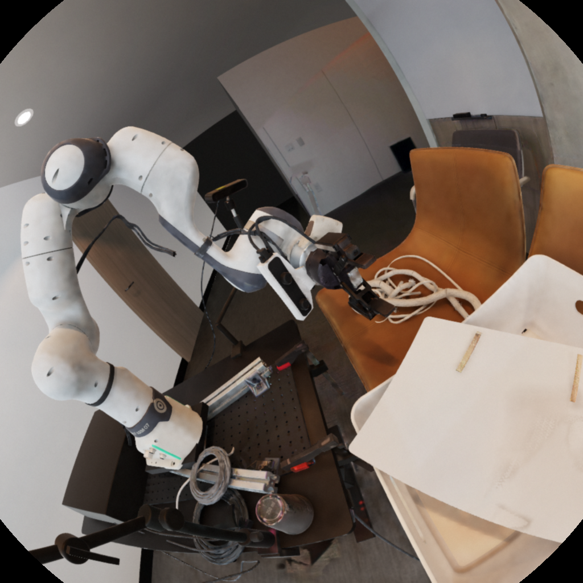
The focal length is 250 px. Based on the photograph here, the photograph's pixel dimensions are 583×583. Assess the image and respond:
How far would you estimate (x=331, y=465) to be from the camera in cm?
36.8

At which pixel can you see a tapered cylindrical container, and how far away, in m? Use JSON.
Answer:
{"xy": [281, 511], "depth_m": 0.275}

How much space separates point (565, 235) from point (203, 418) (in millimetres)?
830

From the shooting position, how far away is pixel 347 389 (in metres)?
1.313

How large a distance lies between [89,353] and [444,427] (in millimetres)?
535

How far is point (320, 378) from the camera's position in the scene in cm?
147.9

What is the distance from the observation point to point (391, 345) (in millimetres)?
524

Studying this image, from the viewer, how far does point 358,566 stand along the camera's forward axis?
0.548m

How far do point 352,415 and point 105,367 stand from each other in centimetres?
42.8

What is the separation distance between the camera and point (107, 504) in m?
0.357

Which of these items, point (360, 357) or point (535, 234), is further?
point (360, 357)

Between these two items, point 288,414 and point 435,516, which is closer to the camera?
point 435,516

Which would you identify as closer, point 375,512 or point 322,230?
point 322,230

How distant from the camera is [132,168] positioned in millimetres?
328

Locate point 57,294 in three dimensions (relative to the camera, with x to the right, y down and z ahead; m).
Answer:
(-0.395, 0.005, 0.303)

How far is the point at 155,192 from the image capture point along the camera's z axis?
0.367 m

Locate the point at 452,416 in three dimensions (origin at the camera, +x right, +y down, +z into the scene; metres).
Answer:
(0.162, 0.125, 0.198)

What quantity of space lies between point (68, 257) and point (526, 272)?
2.460ft

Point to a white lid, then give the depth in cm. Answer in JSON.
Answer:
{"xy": [448, 389], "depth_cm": 22.1}
